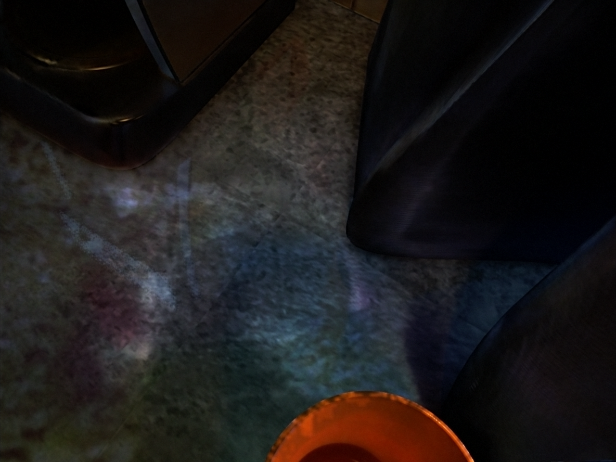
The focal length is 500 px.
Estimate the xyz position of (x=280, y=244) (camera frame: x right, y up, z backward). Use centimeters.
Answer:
(-1.8, -0.9, -33.4)

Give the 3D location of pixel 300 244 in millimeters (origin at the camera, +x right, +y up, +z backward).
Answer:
(-5, -9, -336)

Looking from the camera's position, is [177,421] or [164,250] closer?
[177,421]

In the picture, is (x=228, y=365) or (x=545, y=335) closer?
(x=545, y=335)

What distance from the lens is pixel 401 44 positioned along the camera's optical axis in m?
0.295

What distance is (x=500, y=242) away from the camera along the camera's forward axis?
0.327m

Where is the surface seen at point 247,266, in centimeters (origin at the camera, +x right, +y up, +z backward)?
(-3.9, -2.3, -32.5)

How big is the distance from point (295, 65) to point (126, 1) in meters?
0.163

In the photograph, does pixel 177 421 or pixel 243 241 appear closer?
pixel 177 421

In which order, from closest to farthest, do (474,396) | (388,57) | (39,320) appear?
(474,396), (39,320), (388,57)

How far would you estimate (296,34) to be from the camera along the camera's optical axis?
43.0 centimetres

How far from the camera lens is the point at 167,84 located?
34.2cm

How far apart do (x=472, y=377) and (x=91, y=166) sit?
0.279m

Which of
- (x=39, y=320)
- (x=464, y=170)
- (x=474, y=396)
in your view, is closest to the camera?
(x=474, y=396)

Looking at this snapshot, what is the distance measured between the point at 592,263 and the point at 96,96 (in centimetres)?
30.2

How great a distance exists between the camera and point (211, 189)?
1.146 ft

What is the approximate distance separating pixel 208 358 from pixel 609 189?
257 millimetres

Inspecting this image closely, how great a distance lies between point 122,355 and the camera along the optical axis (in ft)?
0.955

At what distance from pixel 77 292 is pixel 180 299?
6.2cm

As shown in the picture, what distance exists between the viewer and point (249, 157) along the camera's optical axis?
36.5 centimetres

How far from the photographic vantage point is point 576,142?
268mm

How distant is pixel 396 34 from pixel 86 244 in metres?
0.235

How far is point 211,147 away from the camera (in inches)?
14.41
